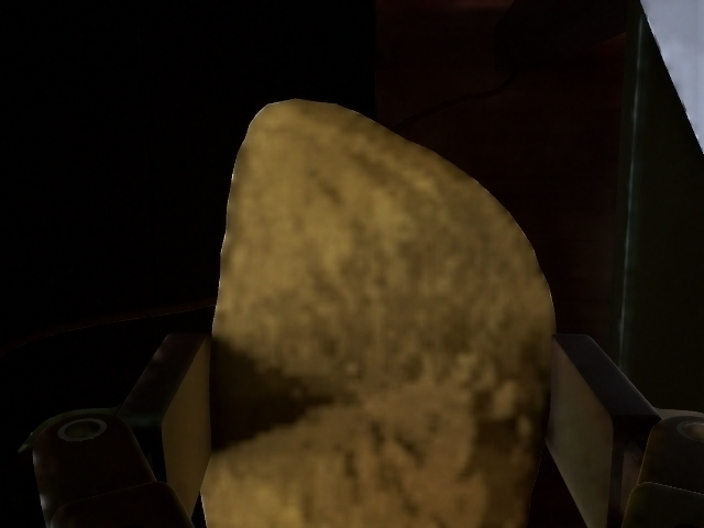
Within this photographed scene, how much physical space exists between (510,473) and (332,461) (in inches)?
1.28

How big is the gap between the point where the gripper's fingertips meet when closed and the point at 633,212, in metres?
0.161

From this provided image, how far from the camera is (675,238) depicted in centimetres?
26.7

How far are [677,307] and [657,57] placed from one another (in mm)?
89

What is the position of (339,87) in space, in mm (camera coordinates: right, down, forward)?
(-9, -131, 550)

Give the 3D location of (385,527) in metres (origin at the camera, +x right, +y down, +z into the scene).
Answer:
(0.006, 0.048, 0.136)

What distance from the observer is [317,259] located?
13.0 cm

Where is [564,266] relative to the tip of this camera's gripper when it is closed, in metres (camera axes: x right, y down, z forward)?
(0.284, -0.017, 0.865)

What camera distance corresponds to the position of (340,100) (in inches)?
21.72

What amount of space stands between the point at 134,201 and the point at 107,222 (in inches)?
1.13

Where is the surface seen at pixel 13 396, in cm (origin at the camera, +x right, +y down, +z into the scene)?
(-28.2, 11.1, 62.0)

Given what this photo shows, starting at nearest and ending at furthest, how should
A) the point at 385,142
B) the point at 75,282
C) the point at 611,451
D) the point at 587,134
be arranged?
the point at 611,451
the point at 385,142
the point at 75,282
the point at 587,134

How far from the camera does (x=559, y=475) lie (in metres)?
1.065

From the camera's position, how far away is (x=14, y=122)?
577mm

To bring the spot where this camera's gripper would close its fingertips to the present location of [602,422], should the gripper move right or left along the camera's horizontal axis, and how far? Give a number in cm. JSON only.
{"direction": "right", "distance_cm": 3.0}

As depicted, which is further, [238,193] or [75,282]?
[75,282]

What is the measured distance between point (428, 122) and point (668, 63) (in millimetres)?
748

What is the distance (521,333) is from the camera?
13.3 centimetres

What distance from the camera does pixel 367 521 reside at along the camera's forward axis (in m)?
0.136

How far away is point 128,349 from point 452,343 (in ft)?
1.688

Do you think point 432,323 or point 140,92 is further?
point 140,92

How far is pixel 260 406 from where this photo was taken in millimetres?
134

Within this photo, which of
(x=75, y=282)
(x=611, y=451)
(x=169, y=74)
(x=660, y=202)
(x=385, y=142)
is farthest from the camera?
(x=75, y=282)

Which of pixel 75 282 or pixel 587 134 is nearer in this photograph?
pixel 75 282

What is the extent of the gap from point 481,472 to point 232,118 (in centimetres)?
46.5

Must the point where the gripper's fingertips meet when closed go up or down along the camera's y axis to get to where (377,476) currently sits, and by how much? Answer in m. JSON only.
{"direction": "down", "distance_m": 0.018}

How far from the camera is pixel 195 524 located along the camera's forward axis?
627 mm
